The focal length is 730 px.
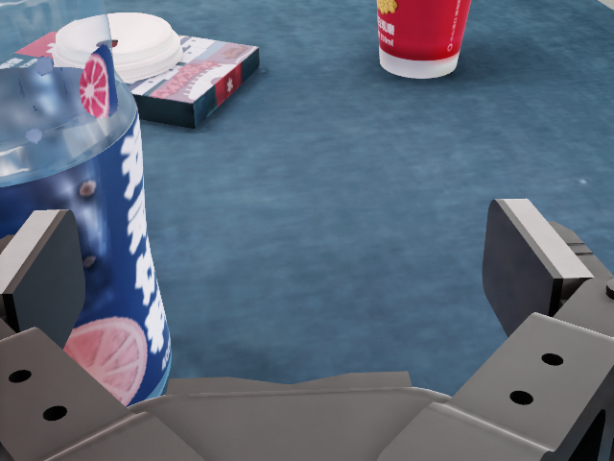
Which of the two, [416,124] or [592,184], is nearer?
[592,184]

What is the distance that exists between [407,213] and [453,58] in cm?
17.2

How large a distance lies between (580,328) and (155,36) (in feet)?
1.37

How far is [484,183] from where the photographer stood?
382 mm

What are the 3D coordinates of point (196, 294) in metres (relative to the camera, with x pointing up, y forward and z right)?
(-0.028, 0.313, -0.048)

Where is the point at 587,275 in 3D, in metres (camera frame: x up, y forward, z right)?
(-0.007, 0.116, 0.045)

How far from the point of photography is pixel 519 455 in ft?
0.22

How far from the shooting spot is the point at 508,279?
0.14 m

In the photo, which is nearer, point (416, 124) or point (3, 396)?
point (3, 396)

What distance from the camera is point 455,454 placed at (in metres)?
0.07

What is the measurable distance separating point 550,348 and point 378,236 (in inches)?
10.19

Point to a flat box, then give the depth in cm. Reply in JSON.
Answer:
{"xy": [203, 83], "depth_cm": 44.4}

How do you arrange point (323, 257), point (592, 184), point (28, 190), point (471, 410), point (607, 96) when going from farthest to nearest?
point (607, 96) → point (592, 184) → point (323, 257) → point (28, 190) → point (471, 410)

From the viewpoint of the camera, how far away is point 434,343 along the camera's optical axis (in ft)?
0.95

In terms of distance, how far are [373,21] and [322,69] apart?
0.10 m

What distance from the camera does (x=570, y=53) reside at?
0.52 metres

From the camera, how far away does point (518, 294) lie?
133 millimetres

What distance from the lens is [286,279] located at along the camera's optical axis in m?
0.32
